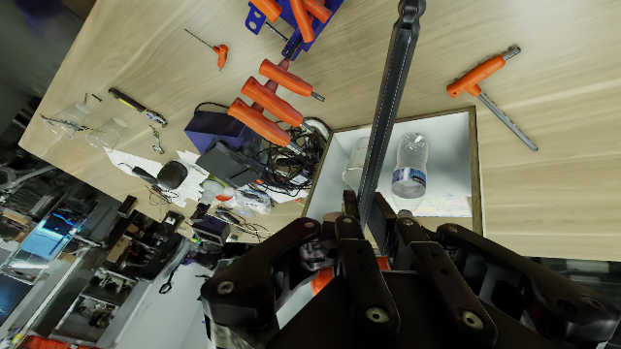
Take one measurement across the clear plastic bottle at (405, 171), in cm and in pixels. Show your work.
True size ≈ 6.3 cm
Edges: (393, 171), (426, 173)
Apparent size = √((426 − 393)² + (173 − 171)²) = 33 px
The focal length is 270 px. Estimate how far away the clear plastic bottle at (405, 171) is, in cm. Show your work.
Distance from the camera = focal length × true size ÷ apparent size = 270 × 6.3 ÷ 33 = 51.5 cm
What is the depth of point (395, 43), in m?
0.093
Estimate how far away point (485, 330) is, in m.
0.068
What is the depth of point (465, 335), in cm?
6.7
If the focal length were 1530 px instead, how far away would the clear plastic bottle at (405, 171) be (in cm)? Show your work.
Distance from the camera = focal length × true size ÷ apparent size = 1530 × 6.3 ÷ 33 = 292.1 cm
